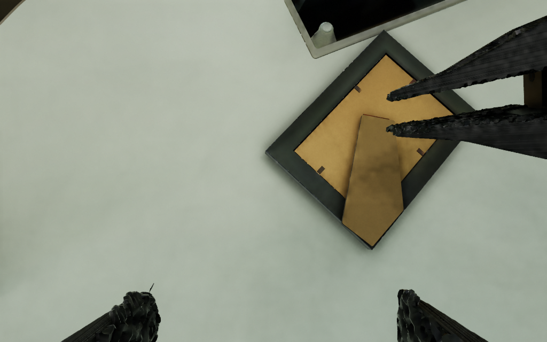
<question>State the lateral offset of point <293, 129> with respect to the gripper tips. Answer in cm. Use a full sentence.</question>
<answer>With respect to the gripper tips, the lateral displacement of point <293, 129> is 1.8 centimetres right.</answer>
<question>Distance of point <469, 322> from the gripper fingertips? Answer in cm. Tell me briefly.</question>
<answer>The distance from the fingertips to point <469, 322> is 31.2 centimetres.</answer>
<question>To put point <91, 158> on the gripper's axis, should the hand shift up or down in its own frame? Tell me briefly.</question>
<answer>Shift down.</answer>
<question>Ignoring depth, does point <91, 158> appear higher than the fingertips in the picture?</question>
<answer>Yes.</answer>
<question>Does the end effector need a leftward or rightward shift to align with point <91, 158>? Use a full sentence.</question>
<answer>From the hand's current position, point <91, 158> is to the left.</answer>
